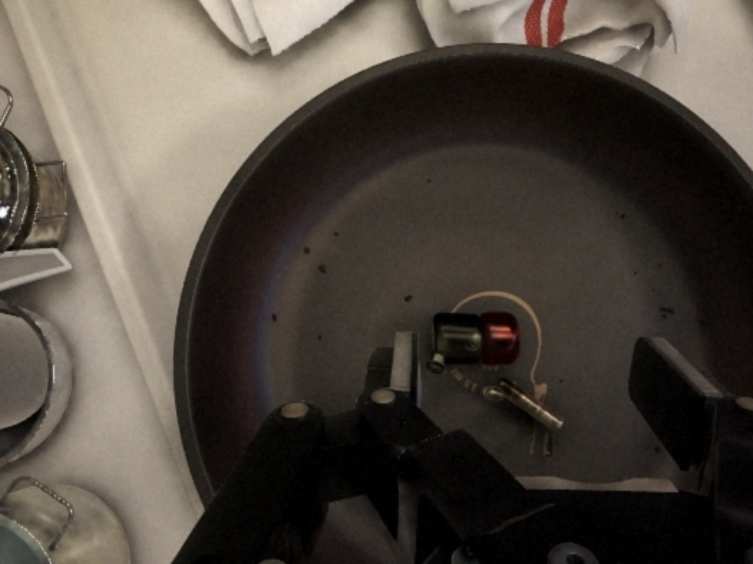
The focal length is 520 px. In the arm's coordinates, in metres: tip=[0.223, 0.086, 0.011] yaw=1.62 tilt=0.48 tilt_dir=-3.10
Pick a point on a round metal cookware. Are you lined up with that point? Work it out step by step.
Round metal cookware: pixel (22, 190)
Going straight down, the gripper lands at: (480, 357)
Offset right in the picture: about -0.244 m
Offset up in the picture: about 0.081 m
Picture right, in the arm's axes = (cos(yaw), sin(yaw)) = (cos(1.62), sin(1.62)) = (-0.049, 0.999)
Picture up, in the arm's axes = (-sin(yaw), cos(yaw)) = (-0.999, -0.049)
Move = offset right * picture right + offset up * picture up = -0.244 * (-0.049, 0.999) + 0.081 * (-0.999, -0.049) = (-0.069, -0.248) m
Target = tip + move = (0.223, 0.086) + (-0.069, -0.248) = (0.154, -0.162) m
Length of the move = sqrt((-0.069)^2 + (-0.248)^2) = 0.257 m
Lined up (within 0.02 m)? 0.257 >= 0.02, so no
